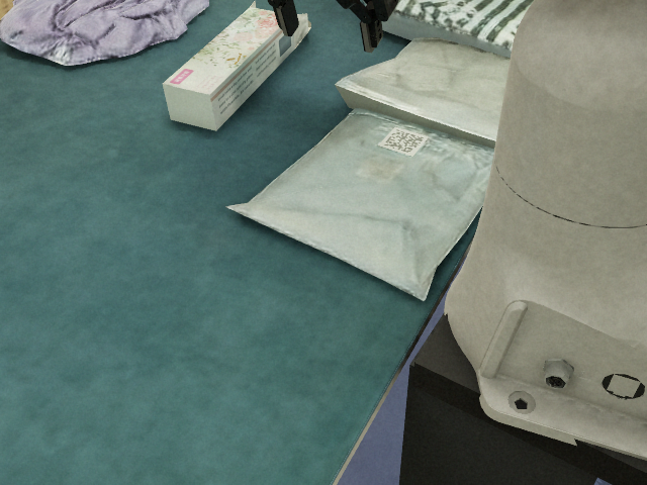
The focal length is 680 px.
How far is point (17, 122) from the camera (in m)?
0.72
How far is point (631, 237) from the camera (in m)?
0.35
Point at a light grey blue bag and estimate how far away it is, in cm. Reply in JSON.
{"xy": [370, 216], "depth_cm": 58.1}
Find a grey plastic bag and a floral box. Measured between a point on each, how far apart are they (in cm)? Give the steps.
Grey plastic bag: pixel (430, 83), depth ≈ 69.9 cm
Floral box: pixel (258, 53), depth ≈ 73.5 cm
Gap across the image ≈ 18.6 cm
Depth gap = 73.5 − 69.9 = 3.6 cm
Straight-line distance = √(gap across the image² + depth gap²) = √(18.6² + 3.6²) = 18.9 cm
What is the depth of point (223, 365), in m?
0.49
